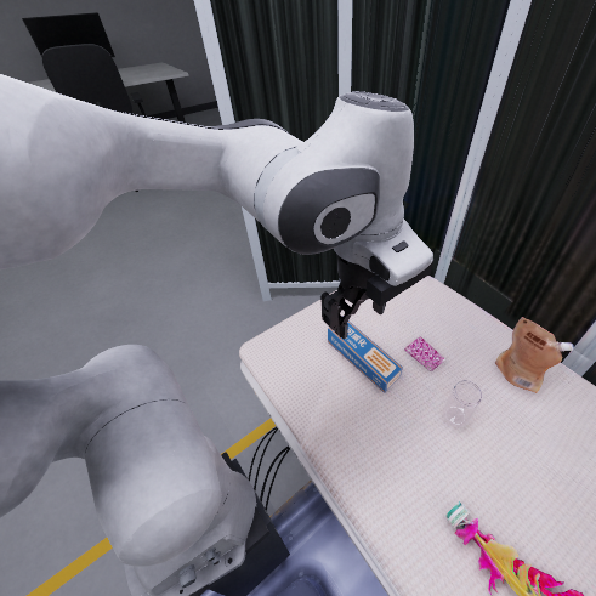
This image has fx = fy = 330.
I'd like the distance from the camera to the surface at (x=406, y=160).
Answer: 317 mm
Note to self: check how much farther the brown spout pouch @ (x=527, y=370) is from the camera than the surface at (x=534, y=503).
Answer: 106 mm
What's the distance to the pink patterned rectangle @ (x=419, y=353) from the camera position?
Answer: 836 mm
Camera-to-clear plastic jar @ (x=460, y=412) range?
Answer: 655 mm
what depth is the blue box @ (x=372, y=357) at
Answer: 806 mm
